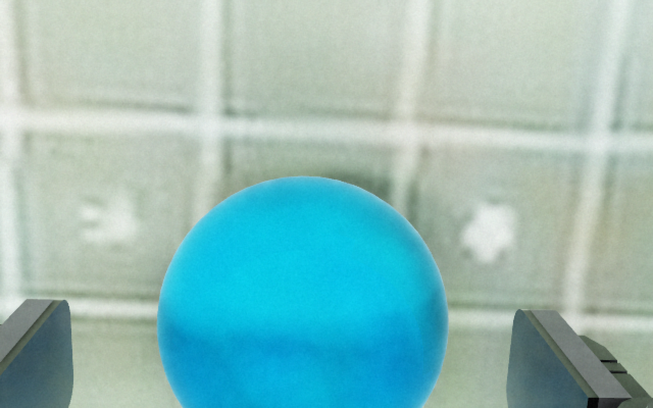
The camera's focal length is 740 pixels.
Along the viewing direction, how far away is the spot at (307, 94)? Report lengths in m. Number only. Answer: 0.184
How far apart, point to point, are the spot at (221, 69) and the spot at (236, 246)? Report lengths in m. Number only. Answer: 0.058
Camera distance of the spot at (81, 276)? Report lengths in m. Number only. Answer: 0.194
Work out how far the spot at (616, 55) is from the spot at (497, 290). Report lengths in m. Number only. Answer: 0.067
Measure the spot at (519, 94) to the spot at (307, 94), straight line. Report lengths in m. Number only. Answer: 0.053
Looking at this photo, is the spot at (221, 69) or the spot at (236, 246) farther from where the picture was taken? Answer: spot at (221, 69)
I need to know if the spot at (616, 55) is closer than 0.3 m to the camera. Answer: yes
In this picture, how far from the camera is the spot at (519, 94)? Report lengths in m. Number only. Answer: 0.186
